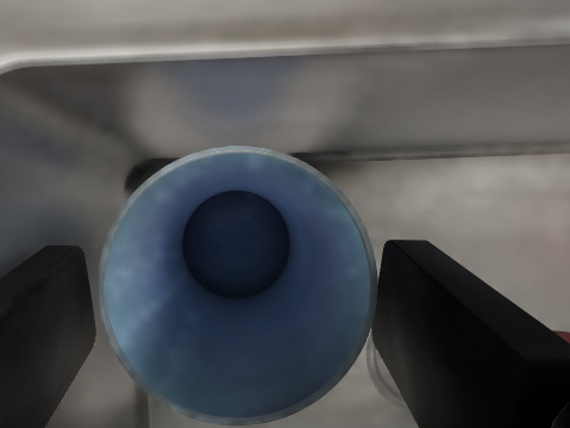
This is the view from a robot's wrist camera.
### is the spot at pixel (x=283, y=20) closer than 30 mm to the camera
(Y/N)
N

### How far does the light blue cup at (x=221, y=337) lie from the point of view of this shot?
94 mm

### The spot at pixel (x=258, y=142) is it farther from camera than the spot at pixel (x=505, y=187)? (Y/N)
N

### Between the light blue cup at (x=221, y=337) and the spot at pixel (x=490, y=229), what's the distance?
101 mm

